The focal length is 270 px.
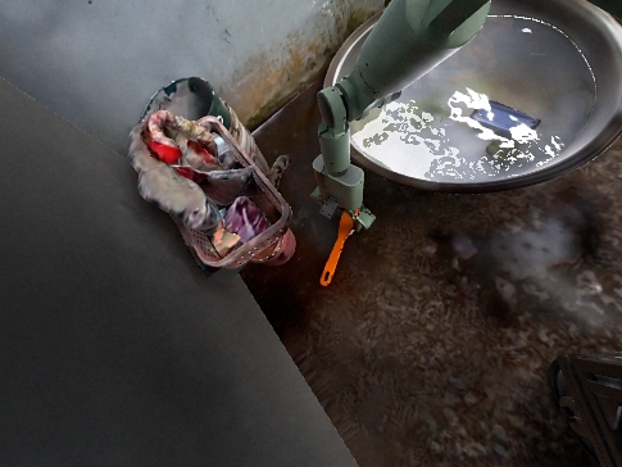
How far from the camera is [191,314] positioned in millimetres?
296

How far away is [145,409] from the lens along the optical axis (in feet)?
0.582

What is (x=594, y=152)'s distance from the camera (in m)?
0.469

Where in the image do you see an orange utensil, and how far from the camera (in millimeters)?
(346, 231), 648 millimeters

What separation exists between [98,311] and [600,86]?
83.4cm

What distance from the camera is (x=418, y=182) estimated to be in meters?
0.518

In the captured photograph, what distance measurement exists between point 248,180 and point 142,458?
305 millimetres

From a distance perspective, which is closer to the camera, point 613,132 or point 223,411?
point 223,411

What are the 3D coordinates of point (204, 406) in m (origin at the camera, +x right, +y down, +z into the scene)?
(-0.088, 0.135, 0.227)

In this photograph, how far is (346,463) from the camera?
1.291 ft

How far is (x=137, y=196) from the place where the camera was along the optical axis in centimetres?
37.2

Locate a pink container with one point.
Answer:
(284, 255)

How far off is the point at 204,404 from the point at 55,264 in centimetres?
15.5

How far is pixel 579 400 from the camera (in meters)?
0.333

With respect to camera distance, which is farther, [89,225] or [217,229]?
[217,229]

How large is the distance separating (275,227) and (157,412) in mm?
221

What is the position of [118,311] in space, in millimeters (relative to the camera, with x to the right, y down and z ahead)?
(-152, 59, 208)

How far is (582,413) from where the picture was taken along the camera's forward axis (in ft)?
1.090

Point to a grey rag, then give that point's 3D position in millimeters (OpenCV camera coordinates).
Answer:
(155, 172), at (-195, -78, 318)

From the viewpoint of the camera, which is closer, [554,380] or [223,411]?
[223,411]
